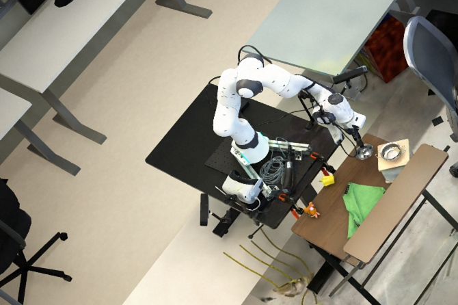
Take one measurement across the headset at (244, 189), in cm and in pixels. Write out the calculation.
Actual span ≈ 18.5 cm
Opposite edges: (224, 183), (258, 194)
Apparent span = √((258 - 224)² + (194 - 183)²) = 36 px
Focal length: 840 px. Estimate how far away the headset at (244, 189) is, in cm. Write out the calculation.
Depth = focal length × actual span / apparent span = 840 × 18.5 / 36 = 431.7 cm
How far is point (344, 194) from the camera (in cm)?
401.3
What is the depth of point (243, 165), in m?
4.300
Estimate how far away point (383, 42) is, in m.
5.136
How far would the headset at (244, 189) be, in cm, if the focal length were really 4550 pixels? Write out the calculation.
Depth = focal length × actual span / apparent span = 4550 × 18.5 / 36 = 2338.2 cm
